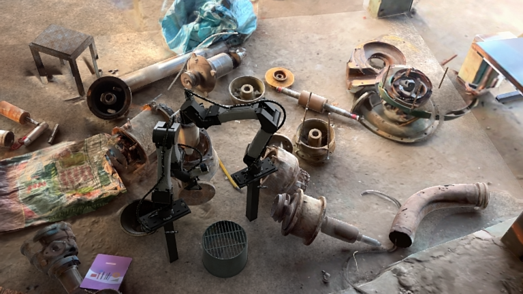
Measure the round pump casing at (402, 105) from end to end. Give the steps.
Real size ≈ 46.9 cm
Edge pixels: (371, 131), (431, 81)
Size in the image = √((431 − 371)² + (131 − 81)²) = 78 px
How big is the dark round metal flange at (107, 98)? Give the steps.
Real size ≈ 26.2 cm
Edge pixels: (86, 98), (131, 98)
Size in the image = 131 − 86 = 45 px
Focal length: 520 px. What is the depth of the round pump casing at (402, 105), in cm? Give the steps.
Distance = focal length × real size ÷ size in the image = 520 × 46.9 ÷ 78 = 312.7 cm
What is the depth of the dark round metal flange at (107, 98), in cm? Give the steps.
Distance = focal length × real size ÷ size in the image = 520 × 26.2 ÷ 45 = 302.8 cm
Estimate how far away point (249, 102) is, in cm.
313.5
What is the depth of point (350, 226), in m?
2.578
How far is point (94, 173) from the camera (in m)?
2.850
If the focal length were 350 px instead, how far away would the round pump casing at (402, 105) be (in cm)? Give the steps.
Distance = focal length × real size ÷ size in the image = 350 × 46.9 ÷ 78 = 210.4 cm
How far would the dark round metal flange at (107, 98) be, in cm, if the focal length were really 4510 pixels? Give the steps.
Distance = focal length × real size ÷ size in the image = 4510 × 26.2 ÷ 45 = 2625.8 cm
